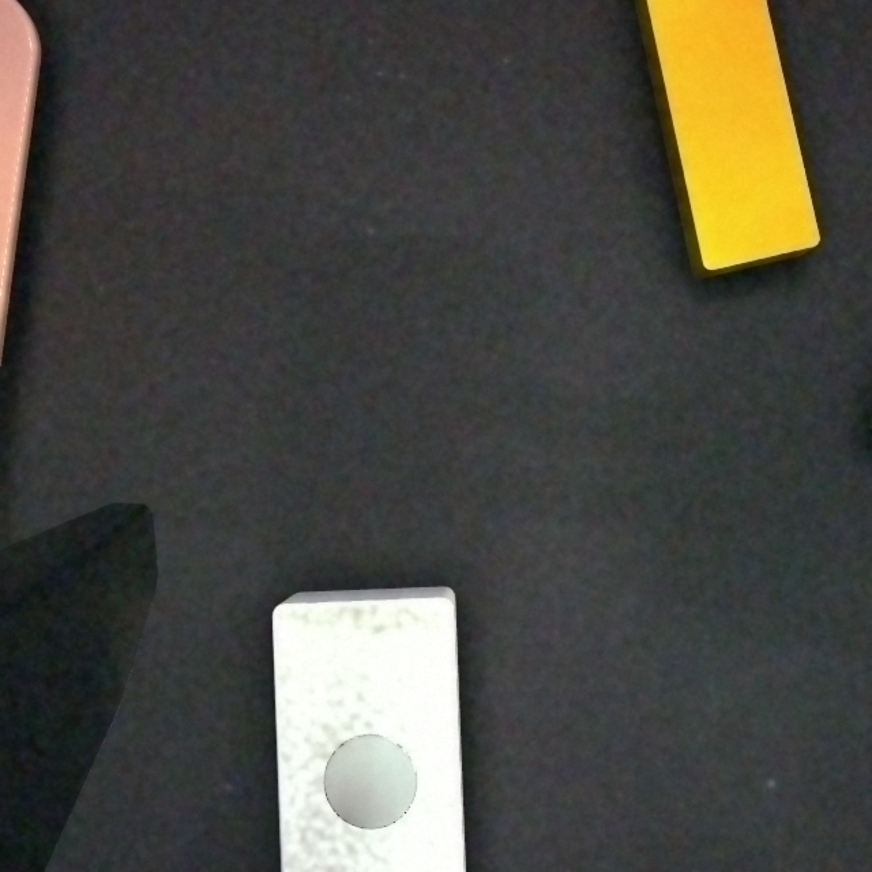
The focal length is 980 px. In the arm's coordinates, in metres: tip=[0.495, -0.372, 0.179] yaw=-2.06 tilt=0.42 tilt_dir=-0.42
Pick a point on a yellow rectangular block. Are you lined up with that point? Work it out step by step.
Yellow rectangular block: pixel (732, 156)
Where the gripper would land: (505, 517)
Error right in the image ~ 0.045 m
Error up in the image ~ 0.078 m
Image right, in the arm's axes = (cos(yaw), sin(yaw)) = (cos(-2.06), sin(-2.06)) = (-0.470, -0.883)
Image up, in the arm's axes = (-sin(yaw), cos(yaw)) = (0.883, -0.470)
Move = error right * image right + error up * image up = 0.045 * (-0.470, -0.883) + 0.078 * (0.883, -0.470) = (0.048, -0.076) m
Target = tip + move = (0.495, -0.372) + (0.048, -0.076) = (0.543, -0.448) m
Distance to move = sqrt(0.048**2 + (-0.076)**2) = 0.090 m
Lined up (within 0.02 m)? 0.090 >= 0.02, so no
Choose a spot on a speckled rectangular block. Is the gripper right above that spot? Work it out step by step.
Speckled rectangular block: pixel (330, 683)
Where the gripper would land: (505, 517)
Error right in the image ~ -0.034 m
Error up in the image ~ -0.033 m
Image right, in the arm's axes = (cos(yaw), sin(yaw)) = (cos(-2.06), sin(-2.06)) = (-0.470, -0.883)
Image up, in the arm's axes = (-sin(yaw), cos(yaw)) = (0.883, -0.470)
Move = error right * image right + error up * image up = -0.034 * (-0.470, -0.883) + (-0.033) * (0.883, -0.470) = (-0.013, 0.046) m
Target = tip + move = (0.495, -0.372) + (-0.013, 0.046) = (0.482, -0.326) m
Distance to move = sqrt((-0.013)**2 + 0.046**2) = 0.048 m
Lined up (within 0.02 m)? 0.048 >= 0.02, so no
